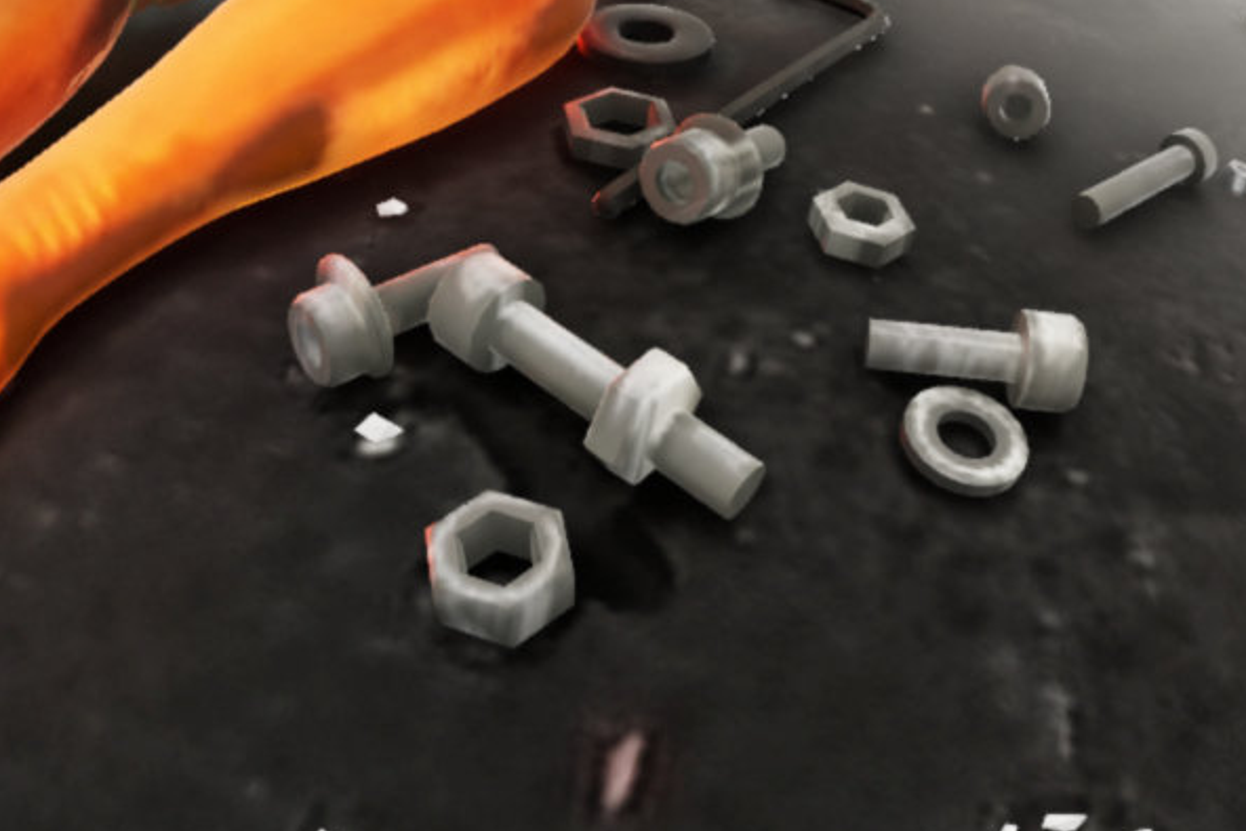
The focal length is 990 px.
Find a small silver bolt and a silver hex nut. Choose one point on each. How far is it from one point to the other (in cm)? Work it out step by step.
Small silver bolt: at (342, 318), depth: about 7.9 cm
Silver hex nut: at (493, 613), depth: about 6.9 cm
Offset in the image plane: about 2.9 cm
Depth offset = 7.9 - 6.9 = 1.0 cm
Distance = sqrt(offset in the image plane^2 + depth offset^2) = sqrt(2.9^2 + 1.0^2) = 3.1 cm
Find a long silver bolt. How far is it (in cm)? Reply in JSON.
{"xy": [655, 404], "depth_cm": 7.6}
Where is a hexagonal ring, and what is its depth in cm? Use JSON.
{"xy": [624, 146], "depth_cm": 10.8}
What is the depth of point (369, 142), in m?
0.104
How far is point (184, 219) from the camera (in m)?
0.093
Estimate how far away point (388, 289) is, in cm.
8.5
